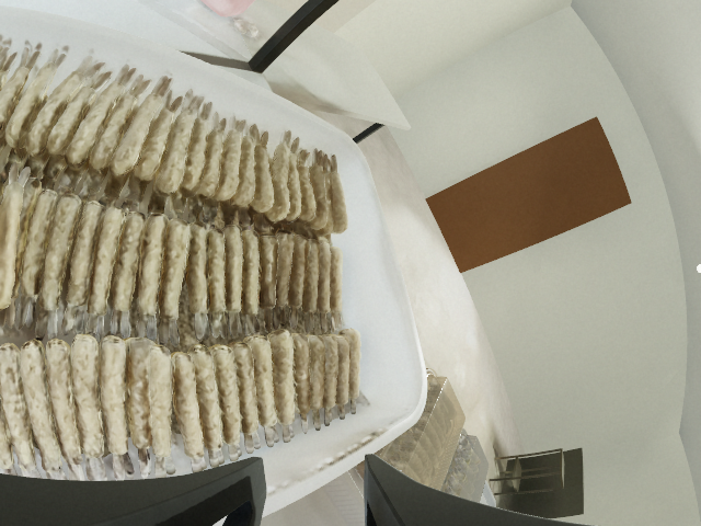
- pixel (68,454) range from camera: 9 centimeters
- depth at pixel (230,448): 18 centimeters
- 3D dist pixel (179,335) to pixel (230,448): 9 centimeters
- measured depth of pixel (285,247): 27 centimeters
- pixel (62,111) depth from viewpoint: 12 centimeters
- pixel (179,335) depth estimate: 18 centimeters
